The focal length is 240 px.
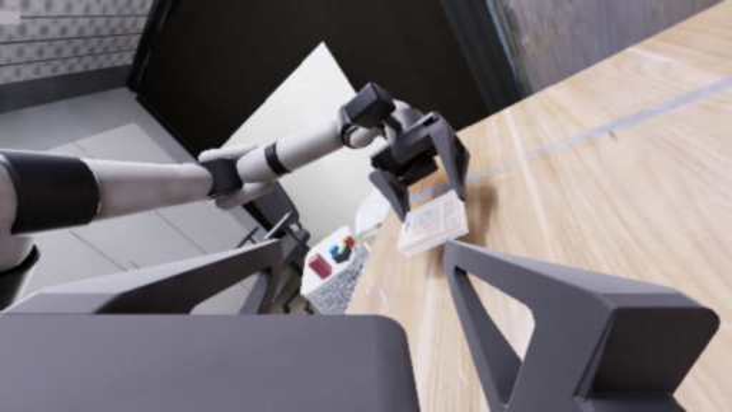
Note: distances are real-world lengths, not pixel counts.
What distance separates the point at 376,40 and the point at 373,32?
0.047m

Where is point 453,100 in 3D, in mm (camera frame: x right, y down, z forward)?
(572, -683, 1589)

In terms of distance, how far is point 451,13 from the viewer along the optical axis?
127.5 cm

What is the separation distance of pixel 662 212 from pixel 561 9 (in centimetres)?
166.1

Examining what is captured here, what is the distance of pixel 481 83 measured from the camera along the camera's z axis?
1416 millimetres

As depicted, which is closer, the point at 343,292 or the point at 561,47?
the point at 343,292

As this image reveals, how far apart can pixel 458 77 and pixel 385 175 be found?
1.512 m

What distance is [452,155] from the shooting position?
256 mm

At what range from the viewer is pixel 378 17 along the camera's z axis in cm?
144.3

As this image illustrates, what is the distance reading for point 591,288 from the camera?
0.047 m

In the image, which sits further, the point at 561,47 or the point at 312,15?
the point at 312,15

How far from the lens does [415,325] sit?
22.0 centimetres

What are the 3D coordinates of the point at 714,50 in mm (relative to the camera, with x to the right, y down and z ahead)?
(378, -169, 266)

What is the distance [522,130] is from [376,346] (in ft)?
1.434

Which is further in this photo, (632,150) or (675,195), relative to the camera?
(632,150)

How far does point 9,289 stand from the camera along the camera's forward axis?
25.7 cm

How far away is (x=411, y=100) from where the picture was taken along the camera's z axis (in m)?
1.667

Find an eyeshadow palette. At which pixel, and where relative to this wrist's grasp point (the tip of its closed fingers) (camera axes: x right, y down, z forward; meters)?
(428, 228), offset (0.061, -0.001, 0.115)
